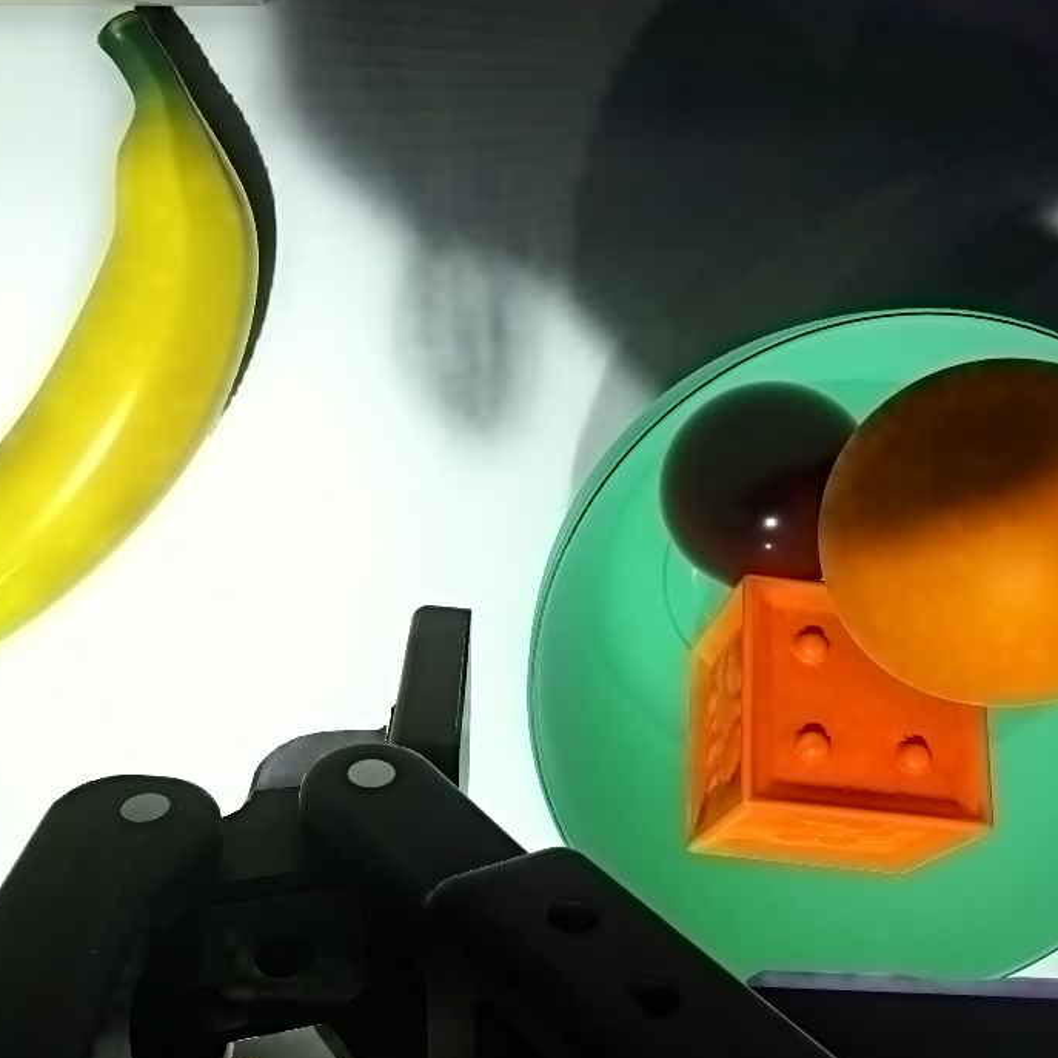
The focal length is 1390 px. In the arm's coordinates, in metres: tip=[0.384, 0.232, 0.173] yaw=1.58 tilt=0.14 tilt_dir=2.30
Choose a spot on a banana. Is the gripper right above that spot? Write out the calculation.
Banana: pixel (16, 549)
Going straight down, the gripper lands at: (613, 460)
Gap right in the image ≈ -0.129 m
Gap up in the image ≈ -0.027 m
Image right, in the arm's axes = (cos(yaw), sin(yaw)) = (cos(1.58), sin(1.58)) = (-0.009, 1.000)
Image up, in the arm's axes = (-sin(yaw), cos(yaw)) = (-1.000, -0.009)
Move = gap right × image right + gap up × image up = -0.129 × (-0.009, 1.000) + (-0.027) × (-1.000, -0.009) = (0.028, -0.129) m
Target = tip + move = (0.384, 0.232) + (0.028, -0.129) = (0.412, 0.103) m
Distance to move = √(0.028² + (-0.129)²) = 0.132 m
Lined up (within 0.02 m)? 0.132 ≥ 0.02, so no
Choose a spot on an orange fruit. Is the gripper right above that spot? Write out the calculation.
Orange fruit: pixel (1038, 575)
Going straight down, the gripper lands at: (613, 460)
Gap right in the image ≈ 0.067 m
Gap up in the image ≈ -0.010 m
Image right, in the arm's axes = (cos(yaw), sin(yaw)) = (cos(1.58), sin(1.58)) = (-0.009, 1.000)
Image up, in the arm's axes = (-sin(yaw), cos(yaw)) = (-1.000, -0.009)
Move = gap right × image right + gap up × image up = 0.067 × (-0.009, 1.000) + (-0.010) × (-1.000, -0.009) = (0.009, 0.067) m
Target = tip + move = (0.384, 0.232) + (0.009, 0.067) = (0.393, 0.299) m
Distance to move = √(0.009² + 0.067²) = 0.068 m
Lined up (within 0.02 m)? 0.068 ≥ 0.02, so no
